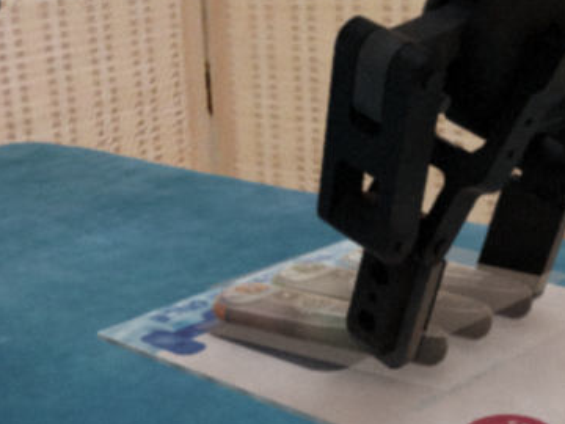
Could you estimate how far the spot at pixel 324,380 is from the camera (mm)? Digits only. 330
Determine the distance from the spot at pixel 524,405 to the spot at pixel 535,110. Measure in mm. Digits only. 78
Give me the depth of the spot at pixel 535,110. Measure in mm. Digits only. 294
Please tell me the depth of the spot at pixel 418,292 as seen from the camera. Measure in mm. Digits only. 314
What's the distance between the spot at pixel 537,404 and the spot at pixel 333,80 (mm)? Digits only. 105
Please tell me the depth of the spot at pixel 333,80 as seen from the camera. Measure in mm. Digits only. 275
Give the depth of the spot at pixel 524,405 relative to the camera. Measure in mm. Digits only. 307
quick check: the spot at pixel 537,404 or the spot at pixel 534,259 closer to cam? spot at pixel 537,404
